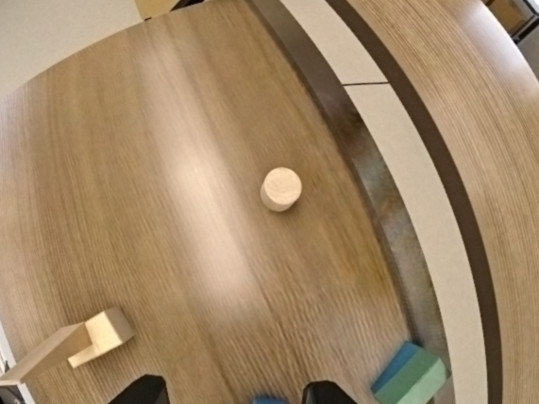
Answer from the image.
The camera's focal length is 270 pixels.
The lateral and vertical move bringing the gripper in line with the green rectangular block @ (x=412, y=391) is 13.7 cm to the right and 7.2 cm down.
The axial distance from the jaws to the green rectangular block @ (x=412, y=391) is 5.9 cm.
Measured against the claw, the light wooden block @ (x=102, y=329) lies left.
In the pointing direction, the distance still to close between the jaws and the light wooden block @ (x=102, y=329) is 9.7 cm.
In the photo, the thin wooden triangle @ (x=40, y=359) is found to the left of the gripper.
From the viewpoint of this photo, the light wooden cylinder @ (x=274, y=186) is 20.4 cm away.
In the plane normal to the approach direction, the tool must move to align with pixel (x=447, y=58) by 12.9 cm to the right and 16.5 cm up.
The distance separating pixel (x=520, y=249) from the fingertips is 17.1 cm.
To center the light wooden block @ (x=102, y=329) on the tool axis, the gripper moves 10.9 cm to the left and 2.8 cm down.
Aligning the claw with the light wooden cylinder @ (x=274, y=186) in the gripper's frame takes 2.8 cm to the right and 8.5 cm up.
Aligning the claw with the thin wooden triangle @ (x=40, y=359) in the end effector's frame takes 12.3 cm to the left and 2.1 cm down.
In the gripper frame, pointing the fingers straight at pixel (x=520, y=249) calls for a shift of 16.3 cm to the right and 5.0 cm up.
